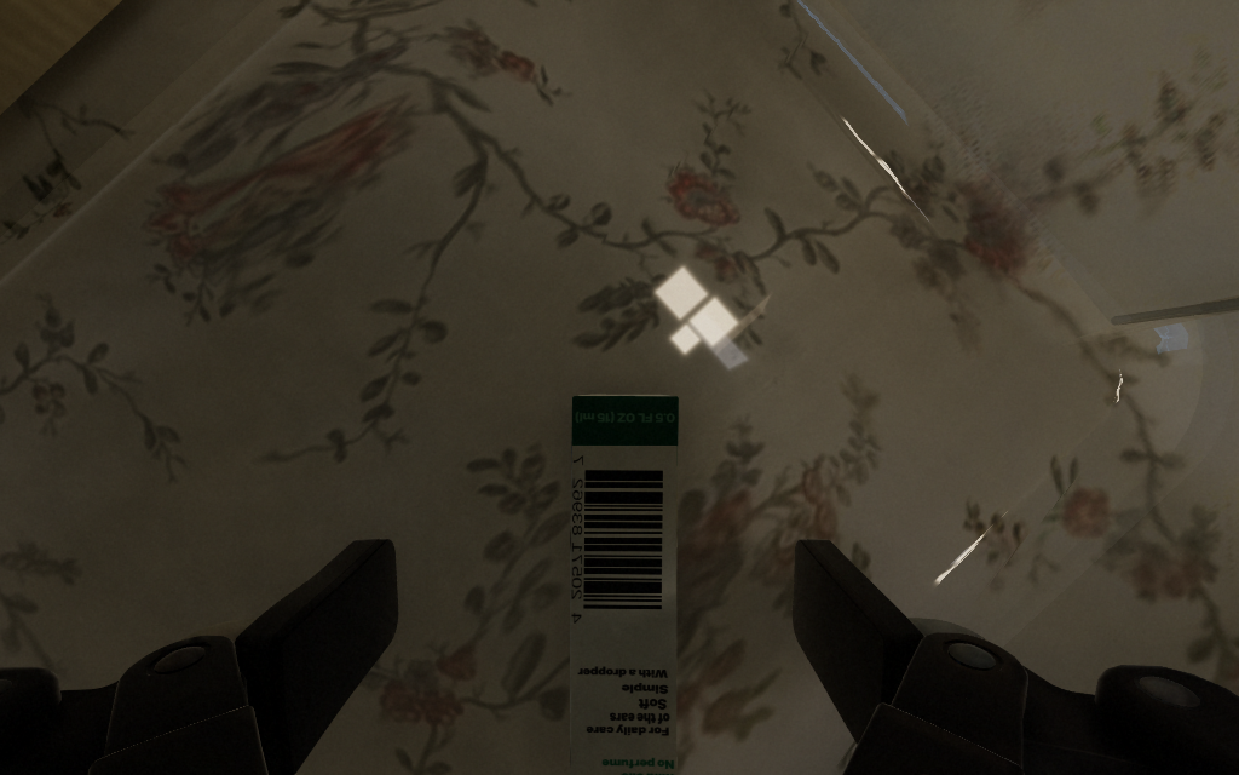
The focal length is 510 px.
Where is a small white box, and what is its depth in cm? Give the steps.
Position in the image: (616, 470)
Endpoints: (569, 584), (676, 585)
Apparent span = √((676 - 569)² + (585 - 584)²) = 107 px
Actual span ≈ 2.2 cm
Distance = focal length · actual span / apparent span = 510 · 2.2 / 107 = 10.5 cm
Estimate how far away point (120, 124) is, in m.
0.16
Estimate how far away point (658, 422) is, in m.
0.10
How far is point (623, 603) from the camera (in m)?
0.10
